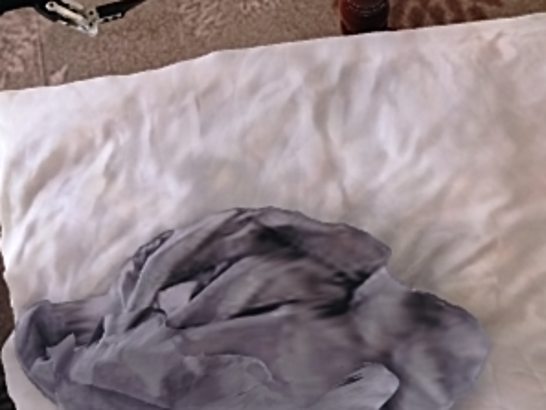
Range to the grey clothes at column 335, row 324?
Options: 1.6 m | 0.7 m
1.6 m

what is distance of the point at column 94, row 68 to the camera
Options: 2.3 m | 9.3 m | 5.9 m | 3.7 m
2.3 m

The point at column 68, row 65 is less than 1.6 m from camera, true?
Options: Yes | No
No

